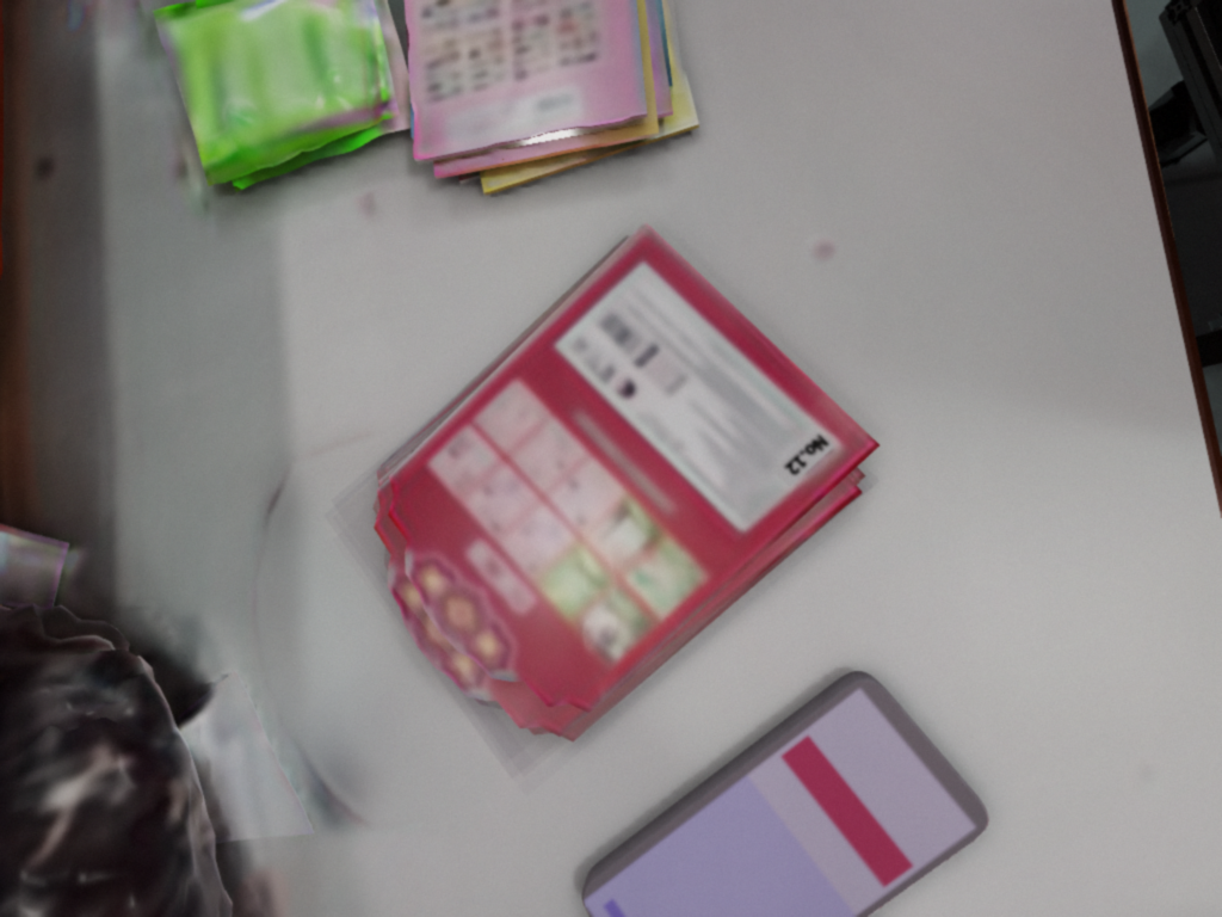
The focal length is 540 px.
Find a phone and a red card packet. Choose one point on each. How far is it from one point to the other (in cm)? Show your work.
Phone: pixel (872, 813), depth: about 21.4 cm
Red card packet: pixel (477, 525), depth: about 23.9 cm
Gap across the image: about 19.6 cm
Depth gap = 23.9 - 21.4 = 2.5 cm
Total distance = sqrt(gap across the image^2 + depth gap^2) = sqrt(19.6^2 + 2.5^2) = 19.8 cm
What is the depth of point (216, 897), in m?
0.225
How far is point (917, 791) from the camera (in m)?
0.212
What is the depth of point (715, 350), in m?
0.228
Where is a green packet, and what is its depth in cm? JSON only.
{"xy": [288, 69], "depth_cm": 26.1}
